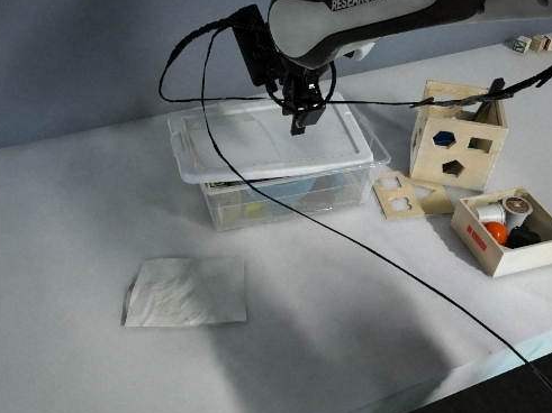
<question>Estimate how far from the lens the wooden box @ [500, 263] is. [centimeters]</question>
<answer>93.7</answer>
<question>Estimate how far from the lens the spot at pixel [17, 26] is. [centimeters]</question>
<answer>101.5</answer>
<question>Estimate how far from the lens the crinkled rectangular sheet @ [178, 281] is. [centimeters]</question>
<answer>91.6</answer>
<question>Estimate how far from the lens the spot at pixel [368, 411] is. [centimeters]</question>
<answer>80.3</answer>
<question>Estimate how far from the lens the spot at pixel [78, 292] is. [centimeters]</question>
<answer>89.7</answer>
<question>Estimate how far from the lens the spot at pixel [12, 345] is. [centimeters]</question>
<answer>82.2</answer>
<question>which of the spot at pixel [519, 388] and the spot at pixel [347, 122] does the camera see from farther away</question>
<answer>spot at pixel [519, 388]</answer>
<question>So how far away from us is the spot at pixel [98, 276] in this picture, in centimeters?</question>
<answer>92.2</answer>
